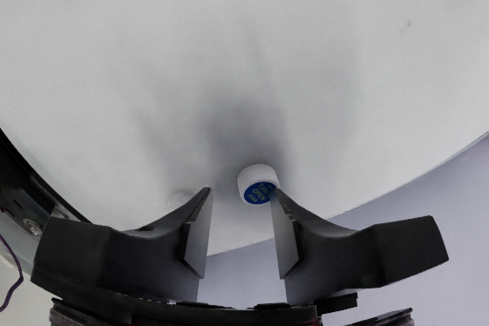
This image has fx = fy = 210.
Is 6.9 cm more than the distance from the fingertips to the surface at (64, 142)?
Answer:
No.
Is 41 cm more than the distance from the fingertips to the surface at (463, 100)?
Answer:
Yes.
